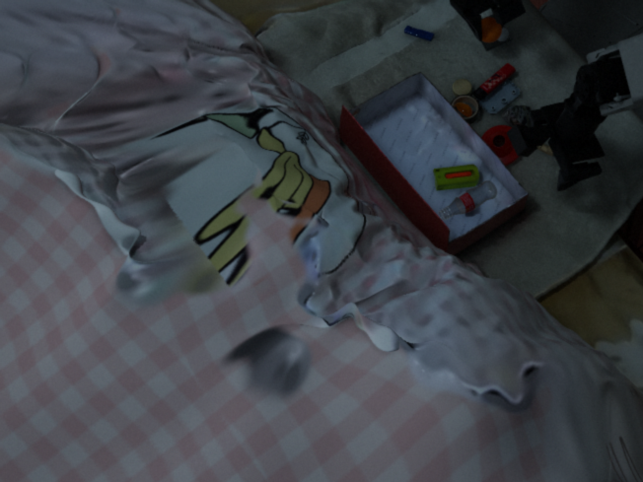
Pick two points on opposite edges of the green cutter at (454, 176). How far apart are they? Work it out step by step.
True size ≈ 7.2 cm
Edge pixels: (435, 179), (479, 174)
Size in pixels = √((479 − 435)² + (179 − 174)²) = 44 px
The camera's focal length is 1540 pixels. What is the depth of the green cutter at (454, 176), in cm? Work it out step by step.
Depth = focal length × true size ÷ size in pixels = 1540 × 7.2 ÷ 44 = 252.0 cm
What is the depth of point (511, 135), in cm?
230.0
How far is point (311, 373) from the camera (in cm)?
214.8
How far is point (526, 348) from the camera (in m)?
2.15
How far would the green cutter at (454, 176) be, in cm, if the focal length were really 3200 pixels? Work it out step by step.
Depth = focal length × true size ÷ size in pixels = 3200 × 7.2 ÷ 44 = 523.6 cm
